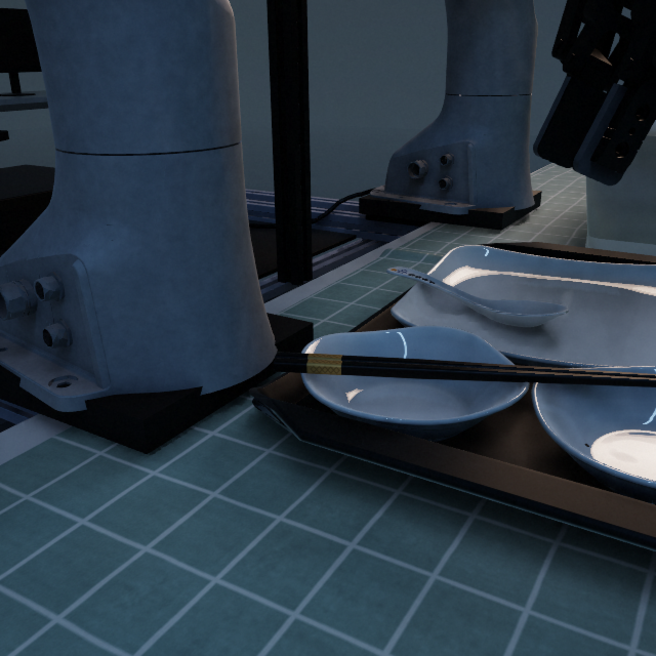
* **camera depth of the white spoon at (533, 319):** 0.503 metres.
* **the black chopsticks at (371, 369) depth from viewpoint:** 0.393 metres.
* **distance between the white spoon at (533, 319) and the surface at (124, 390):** 0.289 metres.
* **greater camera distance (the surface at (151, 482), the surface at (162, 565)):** The surface at (151, 482).
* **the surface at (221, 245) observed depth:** 0.409 metres.
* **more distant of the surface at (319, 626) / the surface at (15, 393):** The surface at (15, 393).
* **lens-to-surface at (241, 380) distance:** 0.428 metres.
